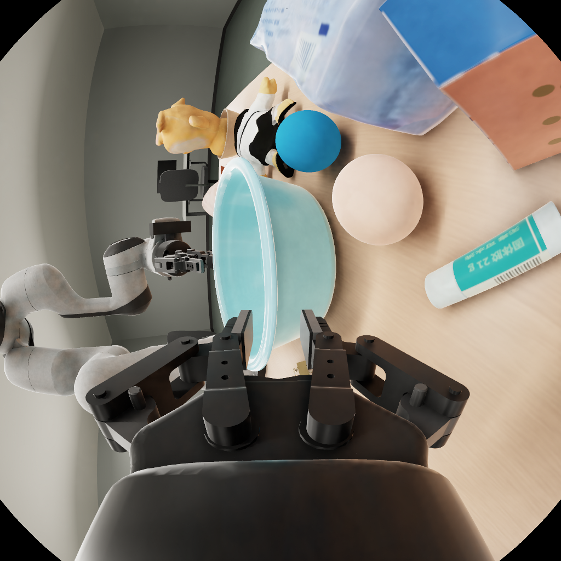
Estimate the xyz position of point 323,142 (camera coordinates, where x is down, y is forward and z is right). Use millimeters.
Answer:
(-115, 181, 36)

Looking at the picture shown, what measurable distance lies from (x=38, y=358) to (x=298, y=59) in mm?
645

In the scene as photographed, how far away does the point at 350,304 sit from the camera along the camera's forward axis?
22.8 centimetres

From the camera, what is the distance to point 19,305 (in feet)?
1.09

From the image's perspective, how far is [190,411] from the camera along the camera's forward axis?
0.06 metres

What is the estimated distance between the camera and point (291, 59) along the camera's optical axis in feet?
0.37

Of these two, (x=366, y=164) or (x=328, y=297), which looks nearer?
(x=366, y=164)

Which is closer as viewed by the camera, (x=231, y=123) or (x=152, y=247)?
(x=231, y=123)

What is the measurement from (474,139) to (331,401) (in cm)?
15.8

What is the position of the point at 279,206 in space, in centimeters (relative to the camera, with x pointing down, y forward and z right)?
(-6.3, 20.3, -0.1)

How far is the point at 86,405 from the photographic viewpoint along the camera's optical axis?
0.30 meters

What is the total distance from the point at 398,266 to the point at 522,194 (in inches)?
4.17

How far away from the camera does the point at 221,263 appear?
385mm

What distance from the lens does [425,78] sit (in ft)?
0.27

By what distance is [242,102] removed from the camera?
46.5cm

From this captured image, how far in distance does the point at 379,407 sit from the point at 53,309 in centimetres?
65.0

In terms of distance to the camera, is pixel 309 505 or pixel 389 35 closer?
pixel 309 505
